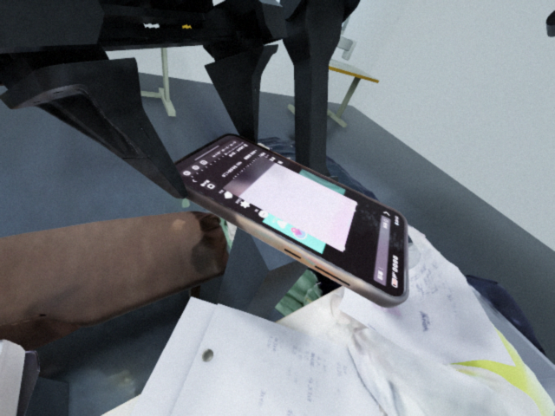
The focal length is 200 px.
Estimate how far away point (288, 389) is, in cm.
26.0
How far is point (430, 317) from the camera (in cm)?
32.6
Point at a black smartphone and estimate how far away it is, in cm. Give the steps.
Position in the image: (281, 198)
Opposite edges: (194, 150), (408, 269)
Size in the image = sqrt((408 - 194)^2 + (269 - 150)^2) = 245 px
Real size ≈ 16.9 cm
Depth = focal length * real size / size in the image = 200 * 16.9 / 245 = 13.8 cm
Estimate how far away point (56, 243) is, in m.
0.54
